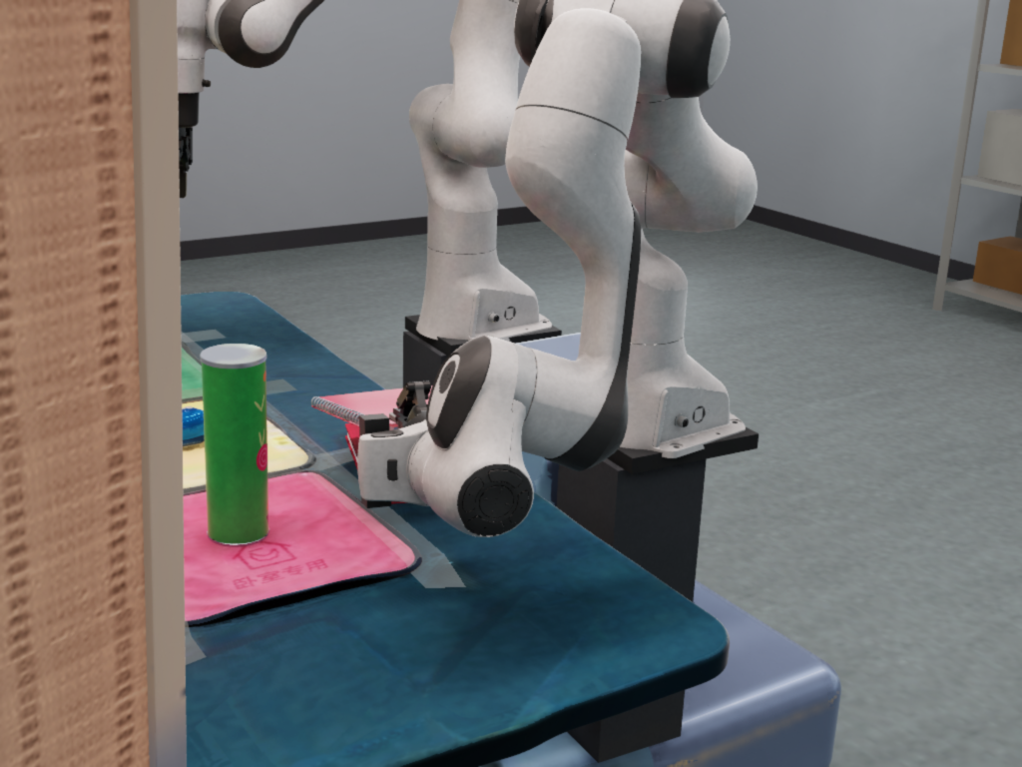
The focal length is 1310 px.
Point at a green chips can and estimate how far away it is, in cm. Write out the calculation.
Location: (235, 390)
Edges: (204, 455), (267, 454)
Span in the image = sqrt((267 - 204)**2 + (455 - 454)**2) = 63 px
True span ~ 6.5 cm
Depth = focal length * true span / span in the image = 1310 * 6.5 / 63 = 135.2 cm
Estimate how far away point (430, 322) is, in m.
2.091
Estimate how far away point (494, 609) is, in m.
1.303
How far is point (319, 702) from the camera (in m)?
1.139
